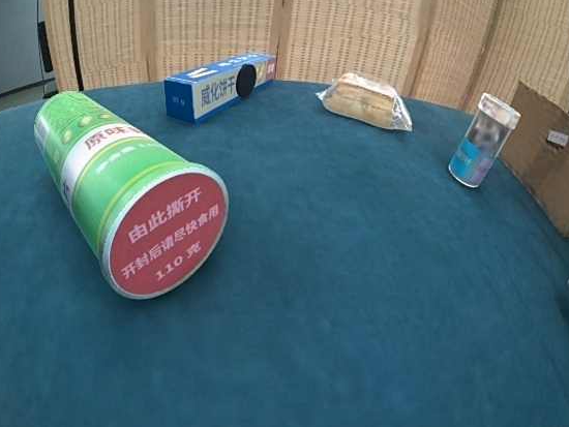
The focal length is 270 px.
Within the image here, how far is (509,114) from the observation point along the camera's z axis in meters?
0.195

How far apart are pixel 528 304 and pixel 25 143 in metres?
0.577

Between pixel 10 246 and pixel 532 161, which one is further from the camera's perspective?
pixel 532 161

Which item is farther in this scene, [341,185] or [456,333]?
[341,185]

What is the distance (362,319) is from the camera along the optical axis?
0.139 m

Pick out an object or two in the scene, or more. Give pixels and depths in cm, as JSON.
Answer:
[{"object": "bread", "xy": [356, 101], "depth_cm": 32.5}, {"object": "blue cookie box", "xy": [226, 81], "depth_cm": 29.1}, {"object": "small cylindrical container", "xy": [491, 140], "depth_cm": 22.3}]

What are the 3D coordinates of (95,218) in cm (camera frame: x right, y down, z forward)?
(-7.6, 0.2, 8.9)

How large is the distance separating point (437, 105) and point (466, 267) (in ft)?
1.623

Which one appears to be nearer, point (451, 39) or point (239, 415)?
point (239, 415)

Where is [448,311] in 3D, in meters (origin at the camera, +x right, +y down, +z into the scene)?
(0.111, 0.065, 0.147)

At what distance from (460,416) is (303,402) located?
0.095 metres

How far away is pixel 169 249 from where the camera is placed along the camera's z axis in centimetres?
11.6

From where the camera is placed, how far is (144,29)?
0.726 metres

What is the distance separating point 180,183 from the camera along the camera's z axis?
102 mm

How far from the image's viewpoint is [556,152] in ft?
0.802

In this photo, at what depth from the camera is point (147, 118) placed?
27.7 centimetres

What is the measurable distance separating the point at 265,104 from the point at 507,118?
0.299 metres

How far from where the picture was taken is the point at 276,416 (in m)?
0.097
